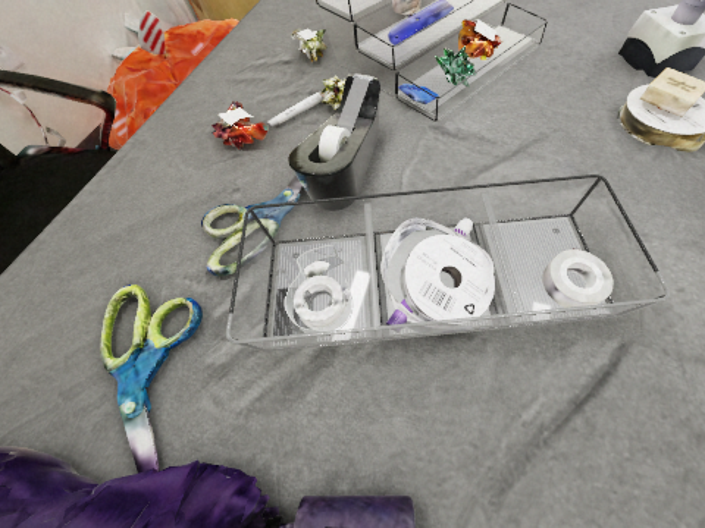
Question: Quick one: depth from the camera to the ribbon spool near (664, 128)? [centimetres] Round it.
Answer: About 32 centimeters.

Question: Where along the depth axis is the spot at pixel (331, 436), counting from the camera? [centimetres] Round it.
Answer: Its depth is about 25 centimeters.

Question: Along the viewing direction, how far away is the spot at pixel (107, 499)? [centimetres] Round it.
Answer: 21 centimeters from the camera.

